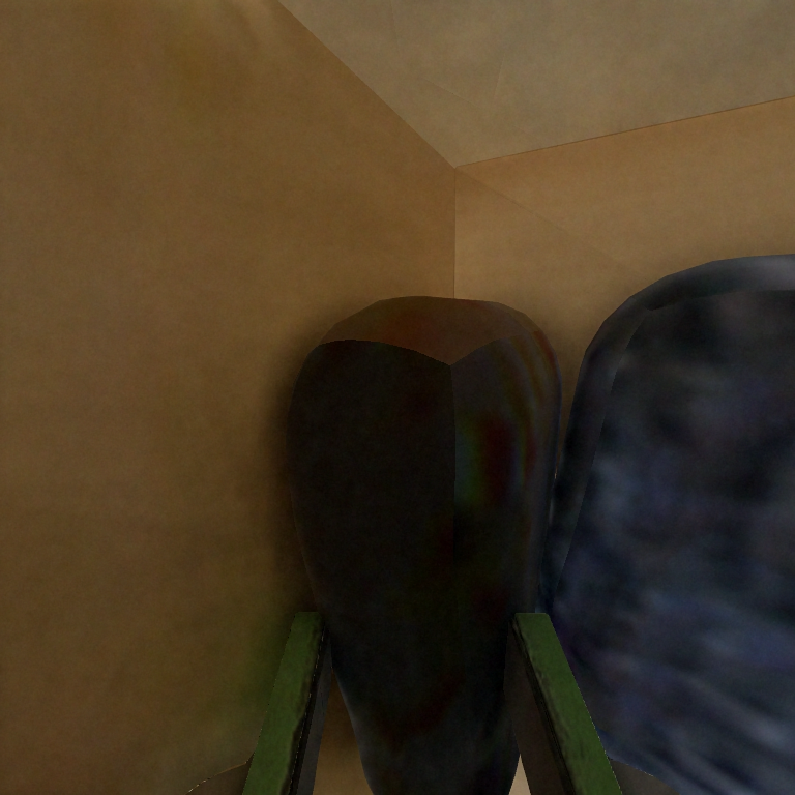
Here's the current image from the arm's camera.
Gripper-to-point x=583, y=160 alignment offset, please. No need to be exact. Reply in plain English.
To center point x=583, y=160 on the tool axis, the gripper moves 6 cm to the right and 12 cm up.

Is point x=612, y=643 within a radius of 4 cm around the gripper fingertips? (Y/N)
N

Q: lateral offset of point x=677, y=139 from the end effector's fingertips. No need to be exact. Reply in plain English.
The sideways correction needed to align the end effector with point x=677, y=139 is 8 cm to the right.

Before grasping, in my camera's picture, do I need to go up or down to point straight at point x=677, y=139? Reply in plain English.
To point straight at point x=677, y=139, the robot's hand shifts in its camera picture up.

